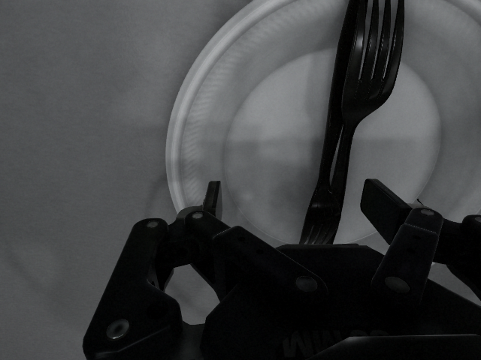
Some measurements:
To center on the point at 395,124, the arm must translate right.
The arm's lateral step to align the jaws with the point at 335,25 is 2.1 centimeters right.
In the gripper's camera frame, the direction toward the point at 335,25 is up.
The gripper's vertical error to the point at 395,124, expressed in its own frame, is 3.5 centimeters up.
